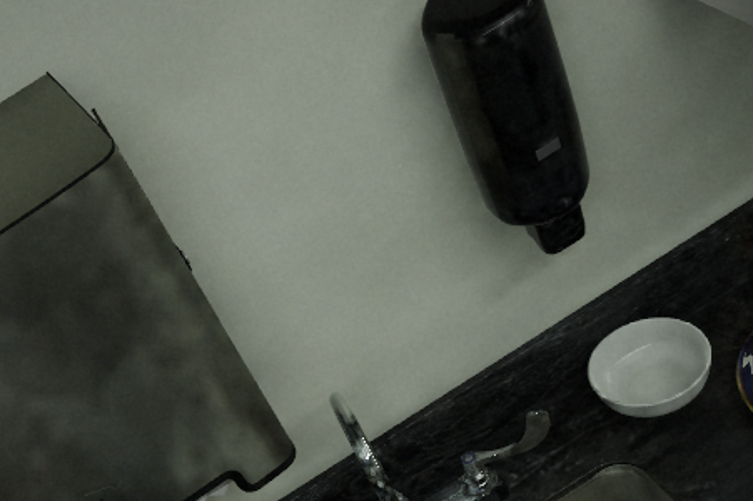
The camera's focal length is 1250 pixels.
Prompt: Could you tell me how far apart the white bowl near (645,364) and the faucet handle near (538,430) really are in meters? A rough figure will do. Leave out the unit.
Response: 0.2

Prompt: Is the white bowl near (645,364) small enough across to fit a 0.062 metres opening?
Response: No.

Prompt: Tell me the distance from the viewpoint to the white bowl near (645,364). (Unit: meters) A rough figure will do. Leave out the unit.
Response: 1.5

